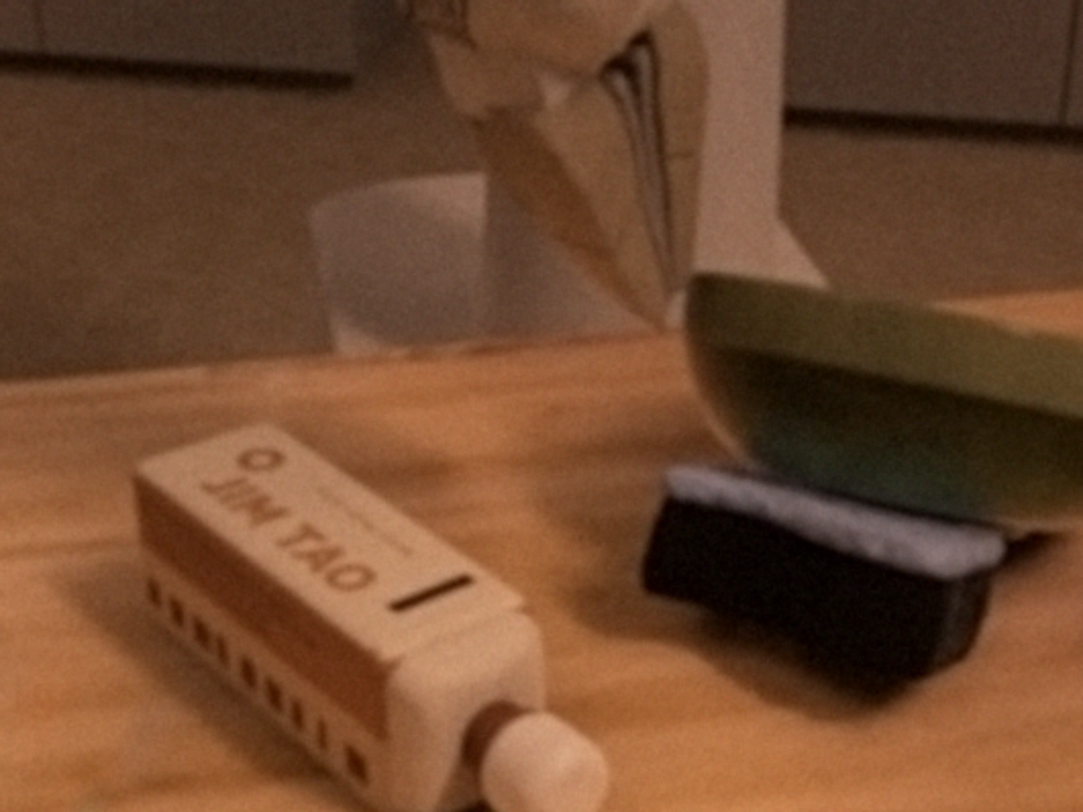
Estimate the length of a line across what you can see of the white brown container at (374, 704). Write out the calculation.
True span ≈ 7.8 cm
Edge pixels: (258, 707), (395, 510)
Span in pixels = √((395 - 258)² + (707 - 510)²) = 240 px
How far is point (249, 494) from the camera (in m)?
0.684
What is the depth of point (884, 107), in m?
2.483
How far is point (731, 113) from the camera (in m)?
1.145
